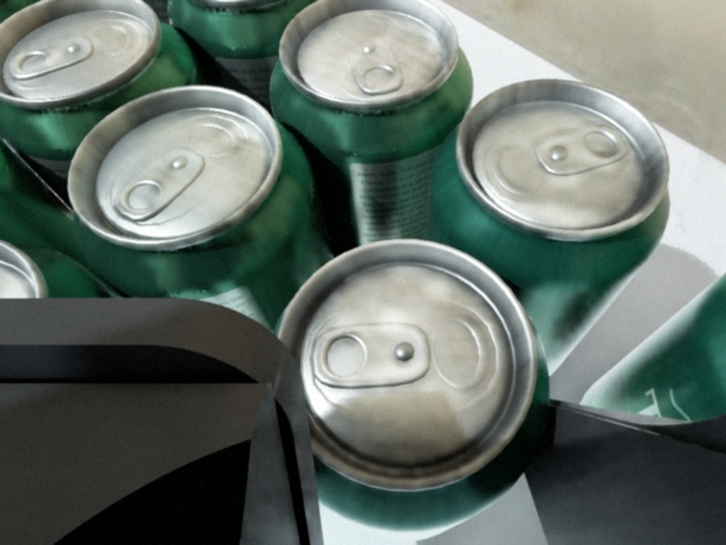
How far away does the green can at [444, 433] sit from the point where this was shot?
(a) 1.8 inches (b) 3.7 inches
(b) 3.7 inches
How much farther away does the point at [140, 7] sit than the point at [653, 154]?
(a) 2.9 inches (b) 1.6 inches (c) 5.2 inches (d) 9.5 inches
(b) 1.6 inches
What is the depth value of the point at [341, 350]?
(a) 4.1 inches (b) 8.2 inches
(a) 4.1 inches
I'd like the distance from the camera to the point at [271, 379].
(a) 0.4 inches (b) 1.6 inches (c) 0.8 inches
(c) 0.8 inches
